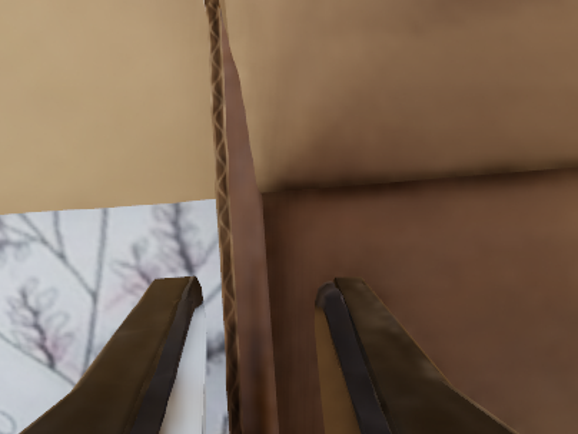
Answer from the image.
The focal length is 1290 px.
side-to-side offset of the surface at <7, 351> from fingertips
3.9 centimetres left
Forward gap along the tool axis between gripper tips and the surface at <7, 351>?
approximately 2.8 centimetres
